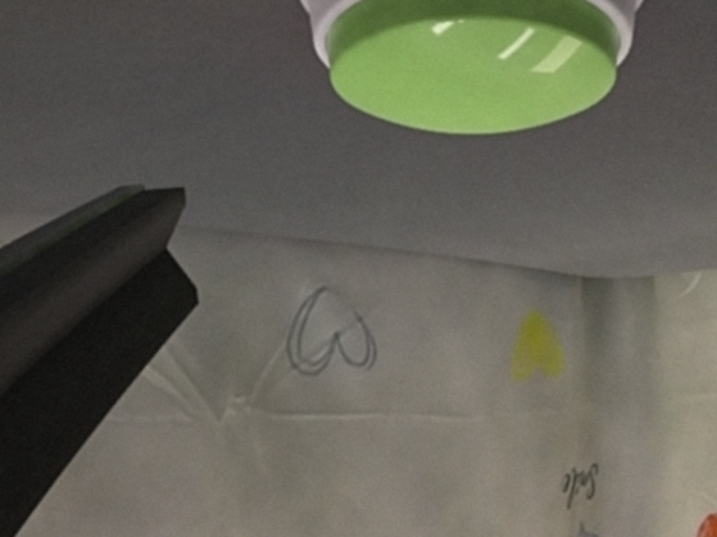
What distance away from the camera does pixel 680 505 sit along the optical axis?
68.3 cm

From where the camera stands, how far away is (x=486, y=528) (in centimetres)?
63.1

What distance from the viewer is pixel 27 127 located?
0.944ft

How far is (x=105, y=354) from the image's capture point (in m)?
0.092

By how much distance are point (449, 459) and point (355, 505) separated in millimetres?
96

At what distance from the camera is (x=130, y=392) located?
1.596 feet

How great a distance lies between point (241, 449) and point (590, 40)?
432 mm

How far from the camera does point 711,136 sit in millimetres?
284

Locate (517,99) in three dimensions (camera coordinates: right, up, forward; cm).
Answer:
(3.4, 3.8, 15.8)

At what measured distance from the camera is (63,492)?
17.89 inches

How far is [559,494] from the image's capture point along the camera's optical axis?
69.0 cm

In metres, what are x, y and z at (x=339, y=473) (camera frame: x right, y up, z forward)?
(-0.017, -0.158, 0.557)

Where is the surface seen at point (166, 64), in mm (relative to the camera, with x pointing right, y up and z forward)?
(-65, 69, 237)

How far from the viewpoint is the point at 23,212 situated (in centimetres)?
43.5

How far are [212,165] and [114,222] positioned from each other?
265 mm
